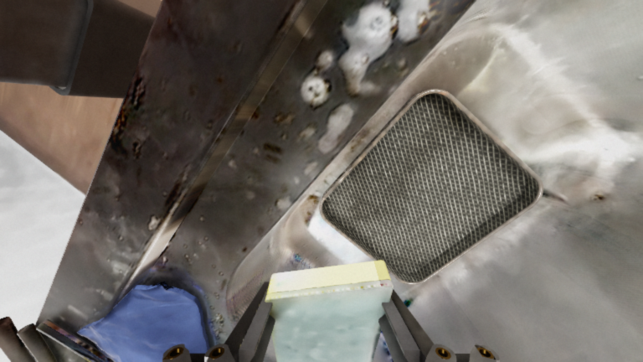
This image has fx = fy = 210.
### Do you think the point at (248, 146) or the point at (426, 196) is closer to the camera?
the point at (248, 146)

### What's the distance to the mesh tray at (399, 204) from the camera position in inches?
~13.7 inches

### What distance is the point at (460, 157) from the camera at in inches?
~12.2 inches

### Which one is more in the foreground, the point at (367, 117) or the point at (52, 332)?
the point at (367, 117)

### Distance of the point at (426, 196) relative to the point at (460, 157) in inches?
~2.9 inches

